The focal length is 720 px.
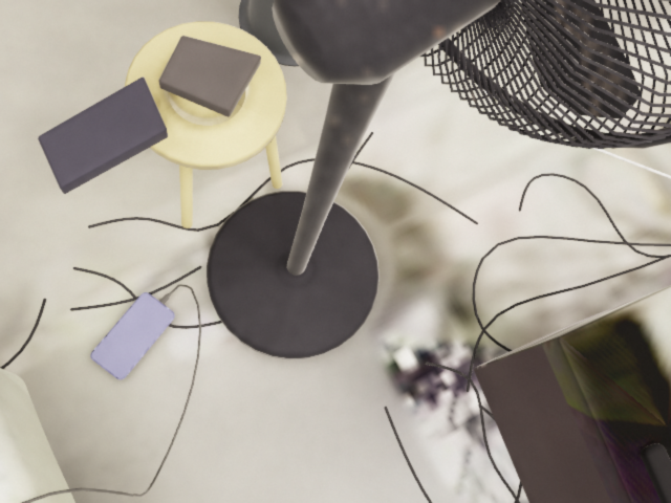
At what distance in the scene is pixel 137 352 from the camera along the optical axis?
1.426 metres

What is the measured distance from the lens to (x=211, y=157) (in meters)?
1.230

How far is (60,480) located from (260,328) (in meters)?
0.475

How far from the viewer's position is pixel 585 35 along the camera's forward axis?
0.516 meters

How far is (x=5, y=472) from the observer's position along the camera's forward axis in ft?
2.978

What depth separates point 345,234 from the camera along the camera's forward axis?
150.8cm

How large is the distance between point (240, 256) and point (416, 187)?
1.412 ft

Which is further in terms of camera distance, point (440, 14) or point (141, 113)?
point (141, 113)

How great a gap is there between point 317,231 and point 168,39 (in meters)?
0.448

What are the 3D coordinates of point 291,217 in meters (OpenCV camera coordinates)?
(-0.090, -0.070, 1.498)

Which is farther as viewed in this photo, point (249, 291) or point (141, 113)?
point (249, 291)

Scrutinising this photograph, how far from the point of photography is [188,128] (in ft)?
4.065

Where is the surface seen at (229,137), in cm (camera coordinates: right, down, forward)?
(-18.3, -19.5, 124.5)

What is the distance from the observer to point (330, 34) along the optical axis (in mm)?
508

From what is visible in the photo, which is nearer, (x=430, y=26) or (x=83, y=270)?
(x=430, y=26)

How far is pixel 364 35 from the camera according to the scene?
0.507 m

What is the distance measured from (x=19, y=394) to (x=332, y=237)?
26.41 inches

